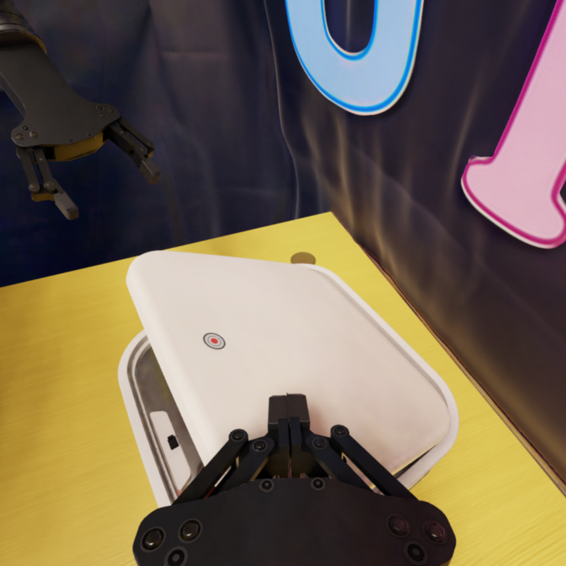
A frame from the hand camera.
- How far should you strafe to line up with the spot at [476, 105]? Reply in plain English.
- Lining my fingers up with the spot at [476, 105] takes a sideways move of 191 millimeters right.
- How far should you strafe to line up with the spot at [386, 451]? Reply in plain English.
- Lining my fingers up with the spot at [386, 451] takes a sideways move of 55 millimeters right.
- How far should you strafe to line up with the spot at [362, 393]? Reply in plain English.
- Lining my fingers up with the spot at [362, 393] takes a sideways move of 51 millimeters right.
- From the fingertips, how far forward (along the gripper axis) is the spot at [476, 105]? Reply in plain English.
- In the gripper's forward direction, the gap from the tips to the spot at [476, 105] measures 240 millimeters.
